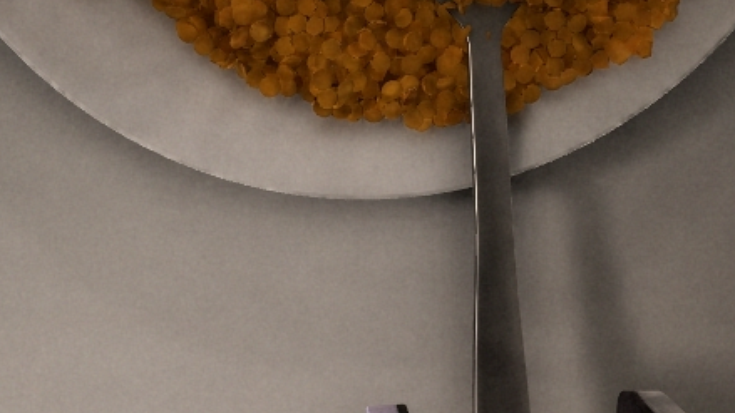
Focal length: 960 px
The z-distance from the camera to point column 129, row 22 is 19.1 cm.
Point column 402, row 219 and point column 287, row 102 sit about 3.9 cm from each other.
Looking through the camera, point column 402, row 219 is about 21.5 cm away.
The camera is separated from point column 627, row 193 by 21.8 cm.
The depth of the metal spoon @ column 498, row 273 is 19.1 cm.
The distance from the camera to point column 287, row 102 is 19.7 cm.
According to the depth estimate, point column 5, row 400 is 21.5 cm from the camera.
